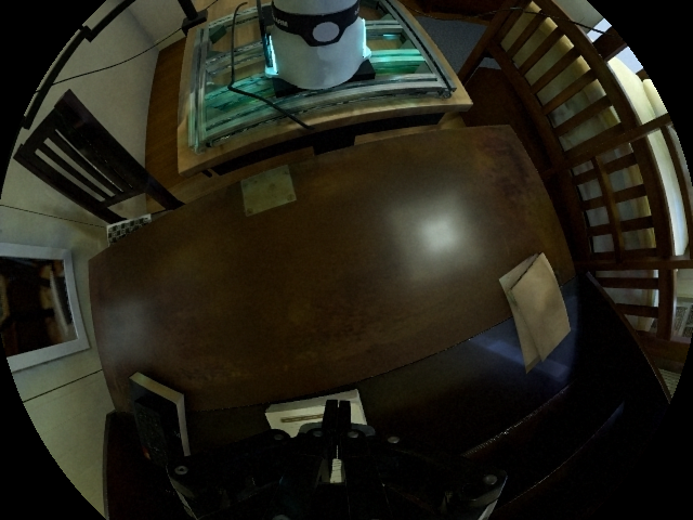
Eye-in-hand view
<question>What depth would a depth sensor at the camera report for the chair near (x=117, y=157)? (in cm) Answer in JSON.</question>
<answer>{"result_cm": 36.0}</answer>
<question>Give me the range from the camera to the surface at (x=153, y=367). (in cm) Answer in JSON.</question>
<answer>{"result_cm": 29.0}</answer>
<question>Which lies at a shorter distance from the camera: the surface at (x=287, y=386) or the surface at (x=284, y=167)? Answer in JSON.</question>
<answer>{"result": "surface at (x=287, y=386)"}</answer>
